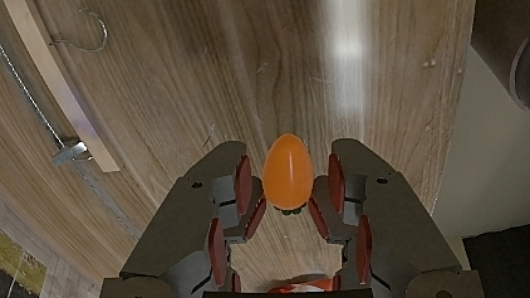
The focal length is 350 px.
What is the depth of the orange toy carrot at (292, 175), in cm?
23.1
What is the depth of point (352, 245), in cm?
22.3
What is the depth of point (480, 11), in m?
0.396
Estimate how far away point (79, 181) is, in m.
0.429
